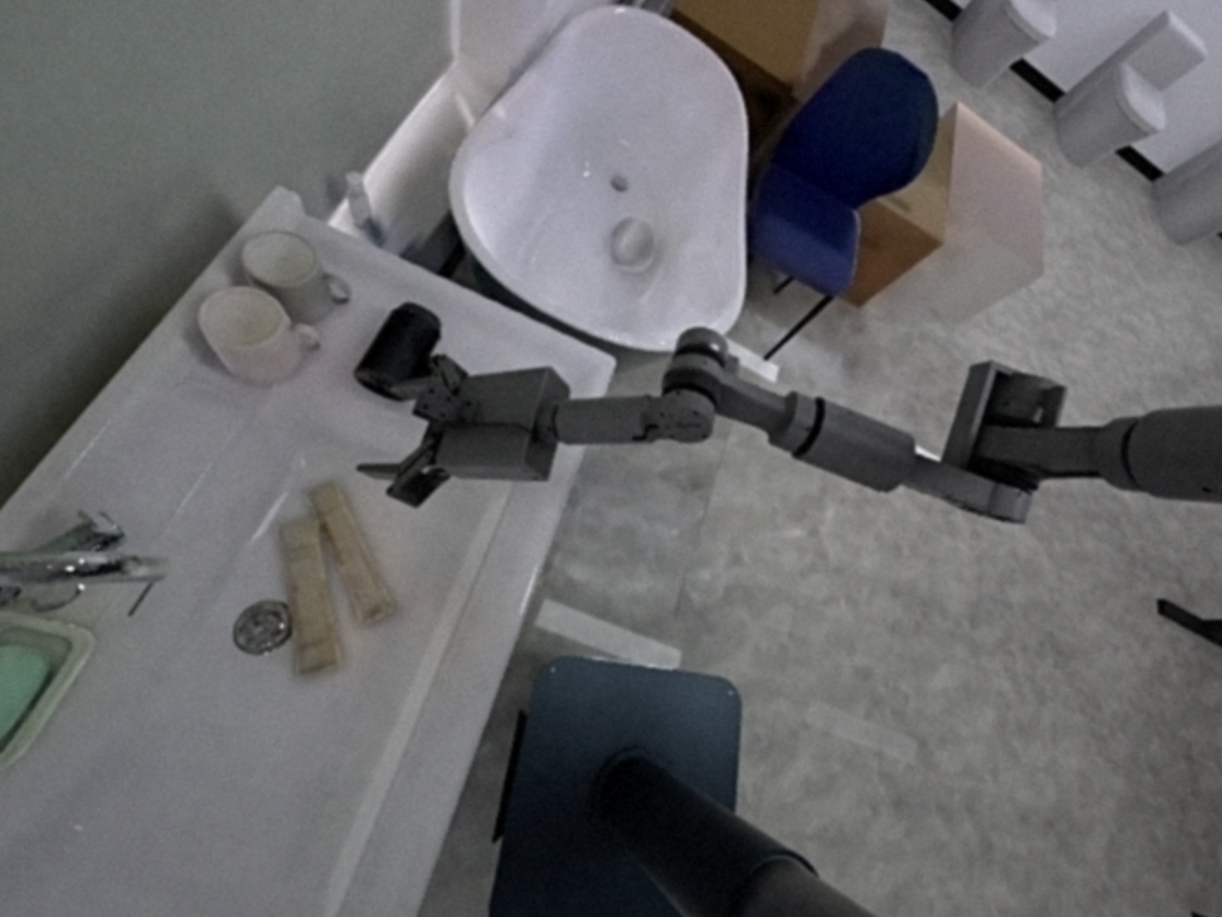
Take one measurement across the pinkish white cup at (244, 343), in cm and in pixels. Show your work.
Physical span ≈ 9.9 cm
Opposite edges: (224, 364), (281, 307)
Apparent span = sqrt((281 - 224)^2 + (364 - 307)^2) = 81 px
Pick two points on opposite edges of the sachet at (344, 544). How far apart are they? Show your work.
Physical span ≈ 20.9 cm
Opposite edges: (318, 485), (378, 617)
Apparent span = sqrt((378 - 318)^2 + (617 - 485)^2) = 145 px
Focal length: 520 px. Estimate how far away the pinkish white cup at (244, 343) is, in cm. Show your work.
Depth = focal length * physical span / apparent span = 520 * 9.9 / 81 = 63.6 cm
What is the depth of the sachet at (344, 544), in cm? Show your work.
Depth = focal length * physical span / apparent span = 520 * 20.9 / 145 = 75.0 cm
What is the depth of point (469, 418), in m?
0.46
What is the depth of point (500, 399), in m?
0.46
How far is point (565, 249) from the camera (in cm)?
168.3
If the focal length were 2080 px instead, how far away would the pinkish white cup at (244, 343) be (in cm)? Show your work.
Depth = focal length * physical span / apparent span = 2080 * 9.9 / 81 = 254.2 cm
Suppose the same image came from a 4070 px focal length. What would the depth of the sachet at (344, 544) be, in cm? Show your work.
Depth = focal length * physical span / apparent span = 4070 * 20.9 / 145 = 586.6 cm
